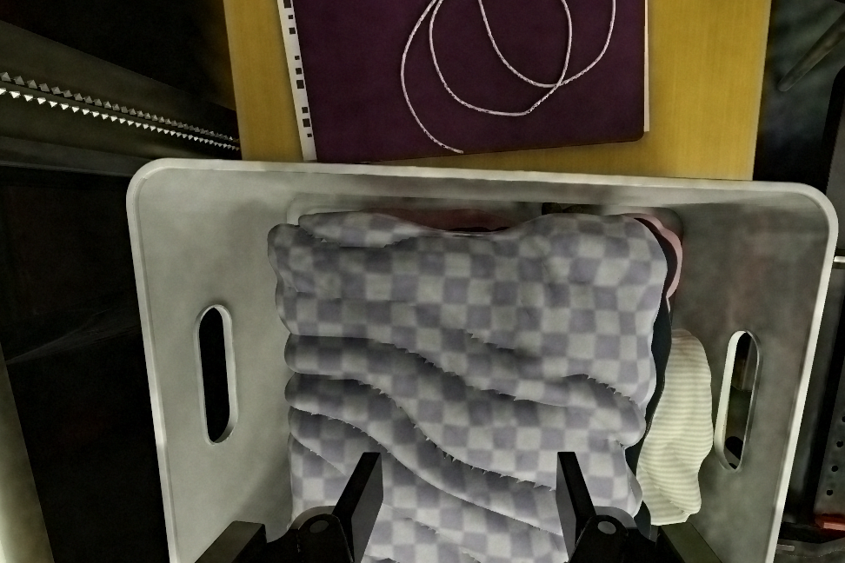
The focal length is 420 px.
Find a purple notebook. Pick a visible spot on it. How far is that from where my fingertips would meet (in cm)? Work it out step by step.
Where the fingertips would meet: pixel (469, 464), depth ~ 17.4 cm
Purple notebook: pixel (350, 0), depth ~ 34.3 cm
Ahead = object depth - fingertip depth = 34.3 - 17.4 = 16.9 cm
Right of the fingertips ~ -10.5 cm
Down from the fingertips ~ -31.3 cm
Distance = sqrt(ahead**2 + right**2 + down**2) = sqrt(16.9**2 + (-10.5)**2 + (-31.3)**2) = 37.1 cm
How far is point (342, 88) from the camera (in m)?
0.357
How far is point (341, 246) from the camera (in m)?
0.210
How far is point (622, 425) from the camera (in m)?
0.213
